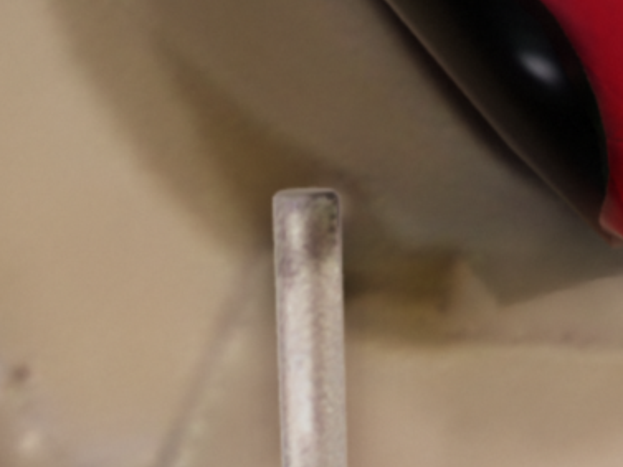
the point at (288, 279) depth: 11.9 cm
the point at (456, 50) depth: 11.0 cm
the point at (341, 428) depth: 12.3 cm
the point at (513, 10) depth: 9.9 cm
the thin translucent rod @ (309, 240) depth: 11.8 cm
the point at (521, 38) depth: 10.1 cm
